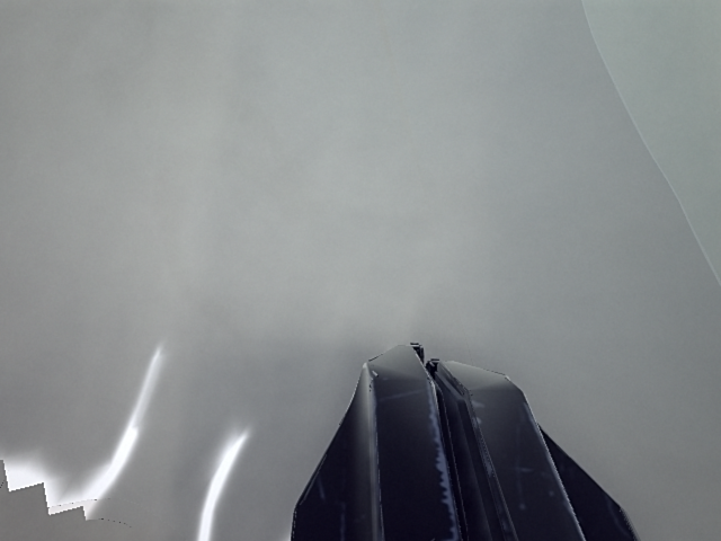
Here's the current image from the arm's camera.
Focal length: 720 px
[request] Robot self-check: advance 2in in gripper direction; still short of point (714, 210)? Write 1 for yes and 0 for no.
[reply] 0
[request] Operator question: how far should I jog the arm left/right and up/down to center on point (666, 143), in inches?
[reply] Right: 2.0in, up: 0.9in
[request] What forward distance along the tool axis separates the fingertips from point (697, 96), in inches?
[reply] 2.3in
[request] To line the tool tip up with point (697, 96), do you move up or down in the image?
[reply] Up
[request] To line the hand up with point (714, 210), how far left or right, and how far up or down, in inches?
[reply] Right: 2.3in, up: 0.5in
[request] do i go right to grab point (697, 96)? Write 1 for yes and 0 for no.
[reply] 1
